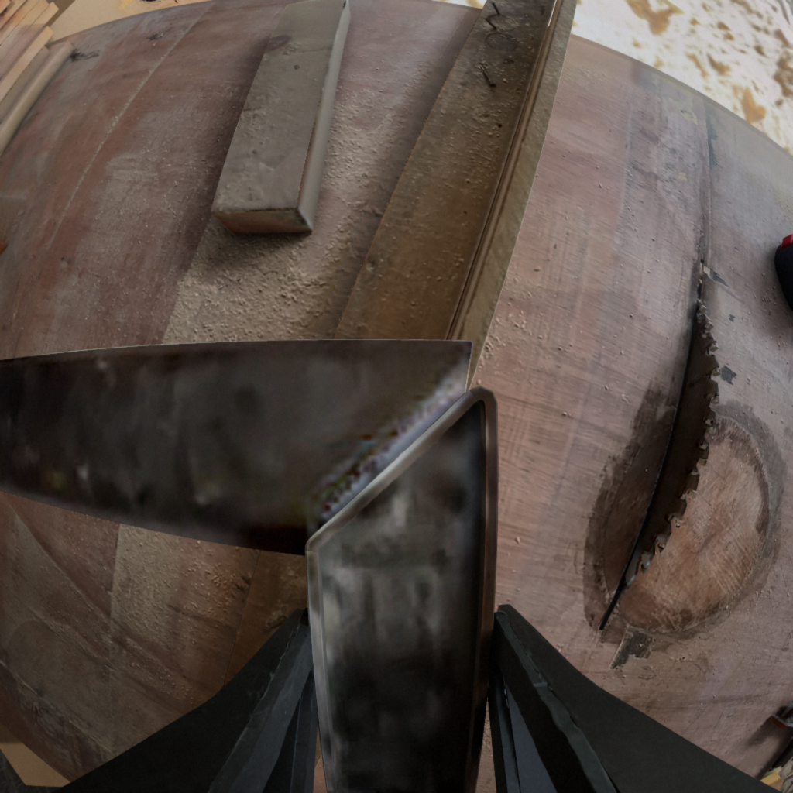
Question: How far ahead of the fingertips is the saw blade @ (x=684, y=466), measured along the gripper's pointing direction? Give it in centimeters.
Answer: 11.2cm

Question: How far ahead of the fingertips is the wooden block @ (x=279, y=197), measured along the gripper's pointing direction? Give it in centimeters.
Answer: 17.3cm

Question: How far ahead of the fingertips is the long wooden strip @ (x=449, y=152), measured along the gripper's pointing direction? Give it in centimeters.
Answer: 18.0cm

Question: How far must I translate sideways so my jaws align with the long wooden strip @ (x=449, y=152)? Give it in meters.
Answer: 0.029m to the right

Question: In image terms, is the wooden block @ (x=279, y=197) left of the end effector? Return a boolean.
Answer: true

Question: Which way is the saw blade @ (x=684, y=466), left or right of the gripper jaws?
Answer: right

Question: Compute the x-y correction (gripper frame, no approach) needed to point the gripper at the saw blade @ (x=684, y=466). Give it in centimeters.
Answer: 16.8cm to the right; 2.7cm down

